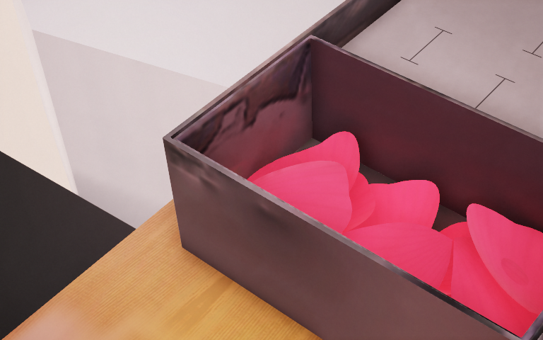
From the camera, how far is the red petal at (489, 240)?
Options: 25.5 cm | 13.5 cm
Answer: 25.5 cm
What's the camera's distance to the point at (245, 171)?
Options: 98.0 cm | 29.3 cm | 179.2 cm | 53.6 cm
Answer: 29.3 cm
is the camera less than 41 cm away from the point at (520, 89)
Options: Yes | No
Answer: Yes
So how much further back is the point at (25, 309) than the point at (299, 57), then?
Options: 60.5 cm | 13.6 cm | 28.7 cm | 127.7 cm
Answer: 60.5 cm
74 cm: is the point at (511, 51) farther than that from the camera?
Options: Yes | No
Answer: No
